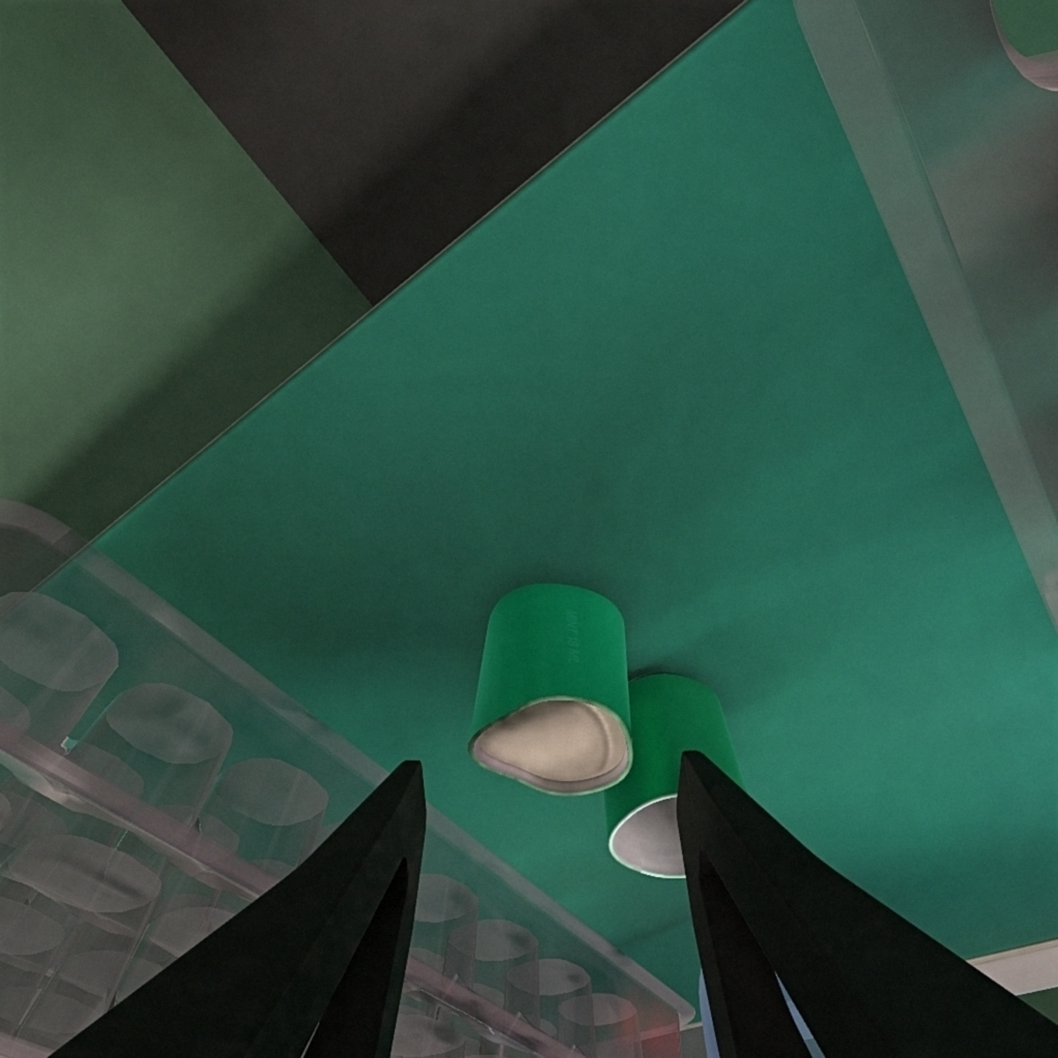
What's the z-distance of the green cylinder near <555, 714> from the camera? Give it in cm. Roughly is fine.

11 cm.

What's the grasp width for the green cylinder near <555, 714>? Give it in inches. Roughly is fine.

1 in.

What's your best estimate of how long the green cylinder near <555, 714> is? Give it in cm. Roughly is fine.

4 cm.

